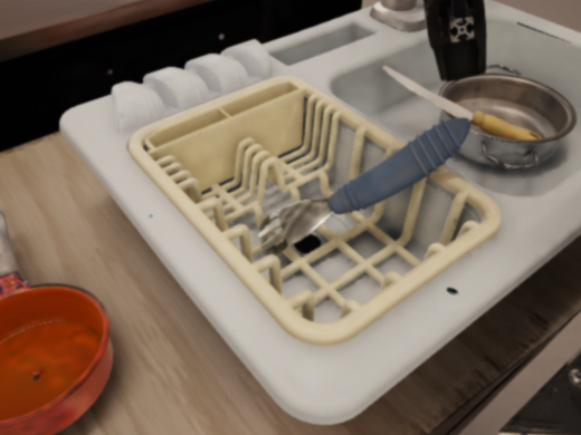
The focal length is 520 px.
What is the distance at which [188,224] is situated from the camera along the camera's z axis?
26.4 centimetres

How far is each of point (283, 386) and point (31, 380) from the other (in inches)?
6.54

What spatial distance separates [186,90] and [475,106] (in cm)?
25.4

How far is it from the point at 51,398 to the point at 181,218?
0.397ft

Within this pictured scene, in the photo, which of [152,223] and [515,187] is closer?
[152,223]

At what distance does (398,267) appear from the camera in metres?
0.31

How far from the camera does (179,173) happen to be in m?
0.28

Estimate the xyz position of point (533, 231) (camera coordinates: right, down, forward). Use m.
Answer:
(0.122, 0.007, 0.263)

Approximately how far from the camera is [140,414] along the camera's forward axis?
0.913 feet

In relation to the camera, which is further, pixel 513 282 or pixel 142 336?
pixel 142 336

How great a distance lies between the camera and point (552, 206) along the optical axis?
10.86 inches

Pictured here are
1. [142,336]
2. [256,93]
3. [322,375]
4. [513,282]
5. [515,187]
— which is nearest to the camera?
[322,375]

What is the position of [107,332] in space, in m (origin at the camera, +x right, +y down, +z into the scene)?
(-0.098, 0.062, 0.276)

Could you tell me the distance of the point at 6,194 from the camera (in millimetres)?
405

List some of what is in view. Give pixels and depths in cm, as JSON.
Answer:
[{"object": "yellow handled knife", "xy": [517, 133], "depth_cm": 38.4}, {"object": "blue handled utensil", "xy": [345, 199], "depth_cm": 29.3}, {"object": "yellow dish rack", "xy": [173, 156], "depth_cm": 29.7}]

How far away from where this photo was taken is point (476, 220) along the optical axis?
0.27 meters

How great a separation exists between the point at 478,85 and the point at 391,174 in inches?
8.08

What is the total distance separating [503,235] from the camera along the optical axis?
26.0 cm
